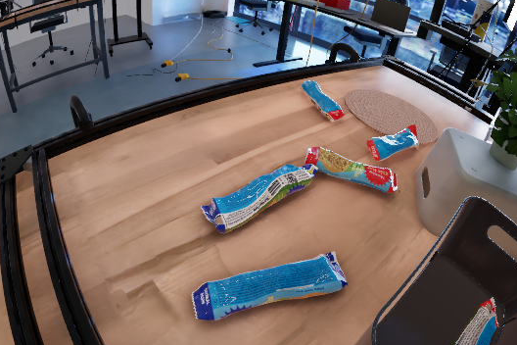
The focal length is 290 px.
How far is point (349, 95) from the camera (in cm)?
54.4
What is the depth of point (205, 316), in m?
0.185
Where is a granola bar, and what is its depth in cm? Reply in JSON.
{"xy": [338, 169], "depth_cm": 33.8}
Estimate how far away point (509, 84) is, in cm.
21.2
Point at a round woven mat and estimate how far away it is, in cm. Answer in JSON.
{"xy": [383, 105], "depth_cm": 53.8}
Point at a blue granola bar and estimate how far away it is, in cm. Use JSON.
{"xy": [243, 210], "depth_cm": 26.7}
